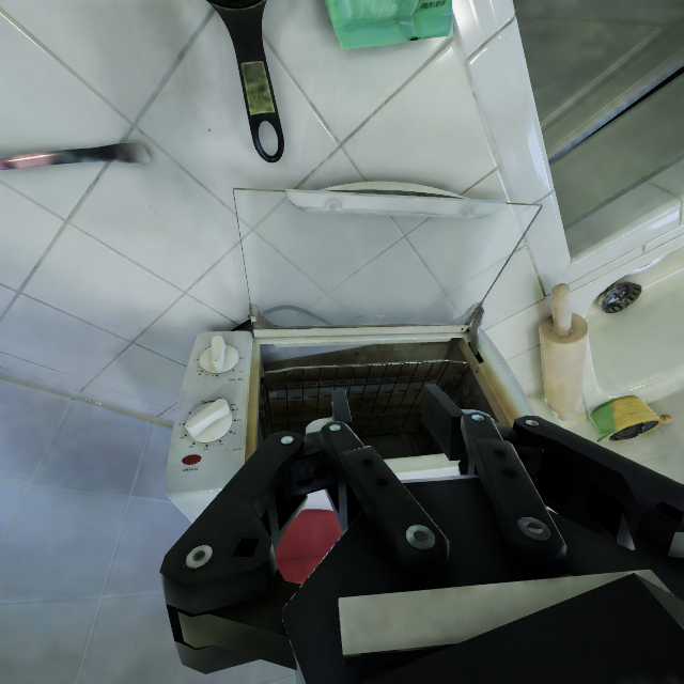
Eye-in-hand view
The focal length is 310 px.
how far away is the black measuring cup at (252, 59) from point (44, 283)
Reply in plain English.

It's about 299 millimetres.

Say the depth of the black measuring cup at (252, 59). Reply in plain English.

Its depth is about 186 millimetres.

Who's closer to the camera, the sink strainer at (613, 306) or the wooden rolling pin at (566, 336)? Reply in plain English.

The wooden rolling pin, it seems.

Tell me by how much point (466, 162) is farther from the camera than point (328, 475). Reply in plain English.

Point (466, 162) is farther by 169 millimetres.

